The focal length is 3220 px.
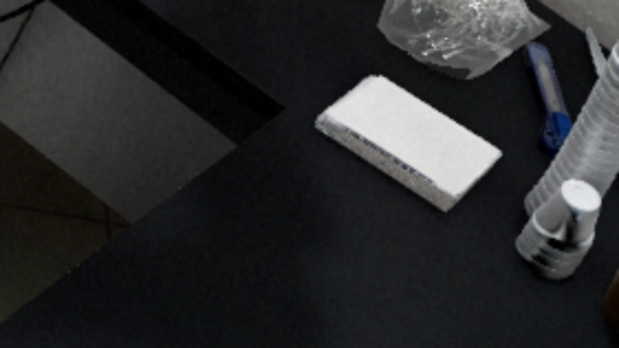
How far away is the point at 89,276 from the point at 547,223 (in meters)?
0.42

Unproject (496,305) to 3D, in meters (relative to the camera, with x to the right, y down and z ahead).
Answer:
(0.158, 0.111, 2.723)

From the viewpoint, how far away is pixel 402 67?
291.0cm

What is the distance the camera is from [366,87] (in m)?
2.85

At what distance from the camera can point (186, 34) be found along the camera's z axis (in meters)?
2.83

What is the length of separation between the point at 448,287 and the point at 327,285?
4.53 inches

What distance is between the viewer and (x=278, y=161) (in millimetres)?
2754

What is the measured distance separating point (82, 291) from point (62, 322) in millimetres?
42

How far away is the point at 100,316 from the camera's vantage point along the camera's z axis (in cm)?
254.2

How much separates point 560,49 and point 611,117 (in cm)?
29.6

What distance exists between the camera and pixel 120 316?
8.365 feet

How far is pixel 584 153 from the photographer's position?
2759mm

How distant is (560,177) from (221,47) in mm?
320

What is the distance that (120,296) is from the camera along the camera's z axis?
2566 millimetres

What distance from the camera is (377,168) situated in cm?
279.6

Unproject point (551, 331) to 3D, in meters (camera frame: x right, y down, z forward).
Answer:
(0.204, 0.133, 2.724)

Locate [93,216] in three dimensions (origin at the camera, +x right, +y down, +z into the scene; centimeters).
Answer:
(-23.7, 4.7, 353.4)
